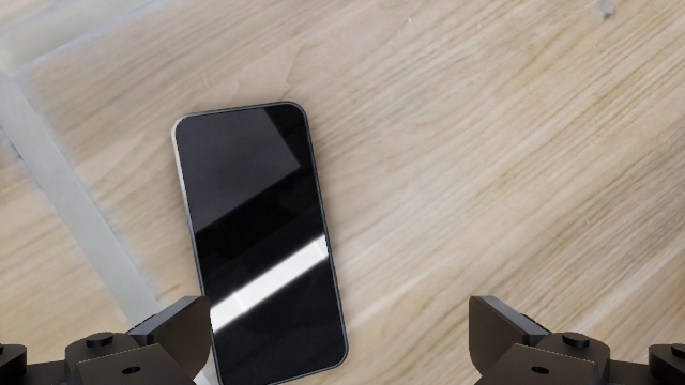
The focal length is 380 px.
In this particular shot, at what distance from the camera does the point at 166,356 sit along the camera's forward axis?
61 millimetres

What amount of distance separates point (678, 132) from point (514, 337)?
0.322 m

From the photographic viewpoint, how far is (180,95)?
228 millimetres

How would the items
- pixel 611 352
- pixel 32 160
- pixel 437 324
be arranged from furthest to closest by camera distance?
1. pixel 611 352
2. pixel 437 324
3. pixel 32 160

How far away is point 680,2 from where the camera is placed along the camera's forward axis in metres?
0.308

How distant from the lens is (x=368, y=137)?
251 mm

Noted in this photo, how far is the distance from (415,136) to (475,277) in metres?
0.107

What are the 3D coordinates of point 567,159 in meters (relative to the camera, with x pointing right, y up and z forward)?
(0.168, 0.024, 0.281)

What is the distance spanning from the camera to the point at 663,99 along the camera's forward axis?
0.301 metres

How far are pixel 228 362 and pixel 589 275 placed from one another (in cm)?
26.0

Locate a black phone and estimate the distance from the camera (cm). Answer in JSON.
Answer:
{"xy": [250, 278], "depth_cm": 21.9}

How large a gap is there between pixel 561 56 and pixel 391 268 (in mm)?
206

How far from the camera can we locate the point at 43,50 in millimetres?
214

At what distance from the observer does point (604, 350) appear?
76 mm

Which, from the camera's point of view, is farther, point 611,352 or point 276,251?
point 611,352

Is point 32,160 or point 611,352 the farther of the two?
point 611,352

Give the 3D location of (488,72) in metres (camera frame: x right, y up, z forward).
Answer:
(0.105, 0.087, 0.270)

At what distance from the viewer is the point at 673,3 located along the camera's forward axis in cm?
30.7
